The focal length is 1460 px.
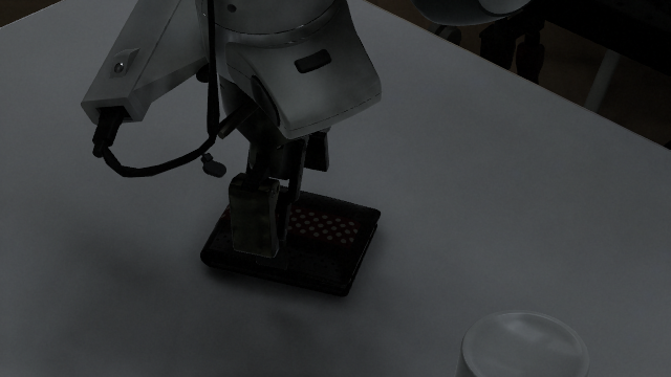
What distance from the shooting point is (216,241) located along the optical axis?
1.022 m

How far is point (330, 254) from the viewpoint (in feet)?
3.327

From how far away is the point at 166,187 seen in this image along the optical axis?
110.4 cm

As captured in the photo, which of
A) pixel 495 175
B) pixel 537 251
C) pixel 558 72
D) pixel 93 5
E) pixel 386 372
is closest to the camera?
pixel 386 372

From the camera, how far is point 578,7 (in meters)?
1.286

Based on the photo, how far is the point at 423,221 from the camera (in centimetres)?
108.4

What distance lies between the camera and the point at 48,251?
3.410 ft

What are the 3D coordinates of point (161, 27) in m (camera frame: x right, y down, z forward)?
(-0.107, -0.099, 0.900)

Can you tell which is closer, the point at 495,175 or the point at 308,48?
the point at 308,48

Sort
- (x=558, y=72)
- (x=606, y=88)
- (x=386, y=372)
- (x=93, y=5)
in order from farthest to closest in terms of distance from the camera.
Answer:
(x=558, y=72), (x=606, y=88), (x=93, y=5), (x=386, y=372)

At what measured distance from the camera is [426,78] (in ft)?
4.069

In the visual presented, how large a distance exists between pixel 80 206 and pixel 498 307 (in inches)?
12.54

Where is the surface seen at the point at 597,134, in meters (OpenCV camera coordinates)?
(0.213, -0.044, 1.183)

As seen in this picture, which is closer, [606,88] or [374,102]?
[374,102]

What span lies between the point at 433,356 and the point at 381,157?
0.225m

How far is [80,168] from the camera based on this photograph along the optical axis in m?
1.120

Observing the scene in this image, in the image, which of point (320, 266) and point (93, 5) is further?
point (93, 5)

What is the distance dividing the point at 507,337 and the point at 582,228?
0.987ft

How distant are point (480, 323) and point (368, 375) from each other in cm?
16.4

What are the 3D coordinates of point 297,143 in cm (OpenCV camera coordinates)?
(-2.5, -2.9, 94.1)

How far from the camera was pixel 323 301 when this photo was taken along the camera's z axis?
1.009 meters

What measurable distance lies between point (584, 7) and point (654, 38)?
0.071m

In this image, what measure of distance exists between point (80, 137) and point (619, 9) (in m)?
0.474
